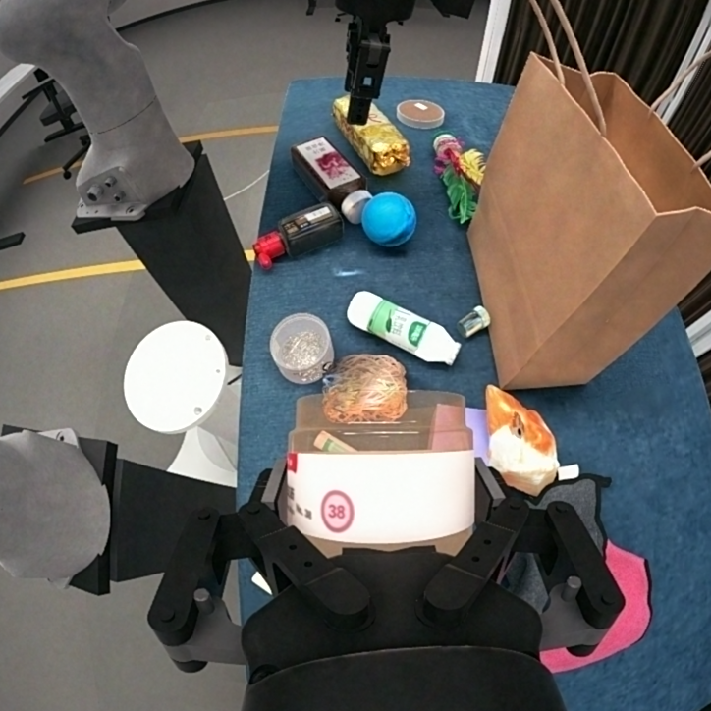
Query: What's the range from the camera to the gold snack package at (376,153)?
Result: The depth is 0.46 metres.
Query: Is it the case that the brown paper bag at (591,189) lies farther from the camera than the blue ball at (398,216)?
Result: no
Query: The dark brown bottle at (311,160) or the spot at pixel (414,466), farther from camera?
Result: The dark brown bottle at (311,160) is more distant.
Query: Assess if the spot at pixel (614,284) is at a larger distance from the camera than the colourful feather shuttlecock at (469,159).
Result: no
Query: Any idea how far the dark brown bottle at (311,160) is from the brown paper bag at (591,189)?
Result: approx 0.38 metres
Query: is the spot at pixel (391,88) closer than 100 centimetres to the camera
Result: yes
